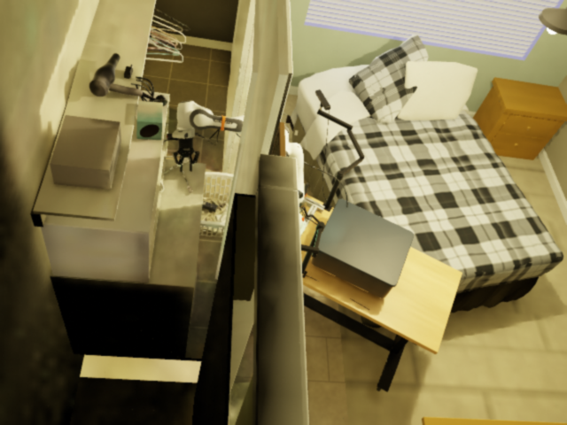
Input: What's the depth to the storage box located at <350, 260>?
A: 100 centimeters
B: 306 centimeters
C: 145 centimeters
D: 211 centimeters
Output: B: 306 centimeters
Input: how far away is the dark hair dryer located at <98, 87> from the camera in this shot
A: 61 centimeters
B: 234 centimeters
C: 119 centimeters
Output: B: 234 centimeters
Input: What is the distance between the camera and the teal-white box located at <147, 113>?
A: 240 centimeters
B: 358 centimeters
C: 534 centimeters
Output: A: 240 centimeters
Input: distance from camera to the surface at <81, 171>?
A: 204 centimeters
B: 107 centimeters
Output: A: 204 centimeters
